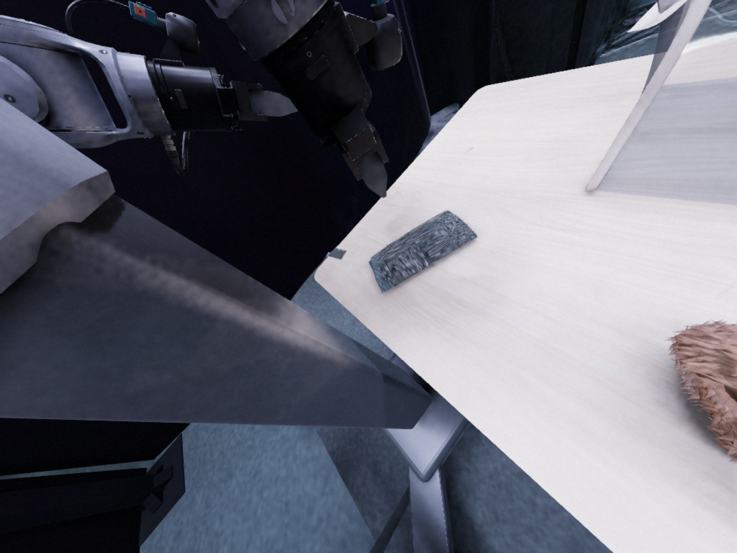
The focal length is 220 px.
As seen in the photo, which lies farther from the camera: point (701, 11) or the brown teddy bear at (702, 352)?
point (701, 11)
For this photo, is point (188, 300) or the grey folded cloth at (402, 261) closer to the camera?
point (188, 300)
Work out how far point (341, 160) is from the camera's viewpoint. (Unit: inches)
48.9 inches
